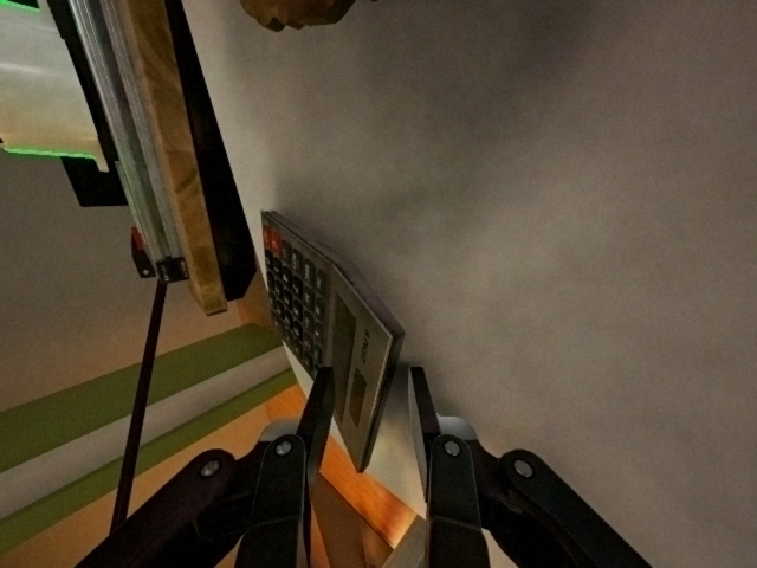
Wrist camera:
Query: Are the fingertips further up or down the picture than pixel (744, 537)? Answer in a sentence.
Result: The fingertips are further up in the picture.
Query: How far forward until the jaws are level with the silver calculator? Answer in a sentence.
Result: Along where the gripper points, the separation between its tips and the silver calculator is 2.8 cm.
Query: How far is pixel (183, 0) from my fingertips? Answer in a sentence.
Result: Measured from the fingertips, pixel (183, 0) is 31.8 cm away.
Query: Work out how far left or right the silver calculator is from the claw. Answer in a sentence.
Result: Compared with the fingertips, the silver calculator sits off to the side by 3.0 cm to the left.
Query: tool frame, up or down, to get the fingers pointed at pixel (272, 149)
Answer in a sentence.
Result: For pointing at pixel (272, 149), the required vertical shift in the gripper's own frame is up.
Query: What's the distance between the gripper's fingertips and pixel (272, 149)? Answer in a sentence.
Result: The straight-line distance between the gripper tips and pixel (272, 149) is 15.6 cm.
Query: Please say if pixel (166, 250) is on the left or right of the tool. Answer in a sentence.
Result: Pixel (166, 250) is positioned to the gripper's left.
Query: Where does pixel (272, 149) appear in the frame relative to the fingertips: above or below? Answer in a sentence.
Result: Pixel (272, 149) appears above the fingertips in the frame.
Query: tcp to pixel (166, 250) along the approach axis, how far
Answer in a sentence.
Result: The forward offset of pixel (166, 250) from the gripper's fingertips along the gripper's axis is 29.4 cm.
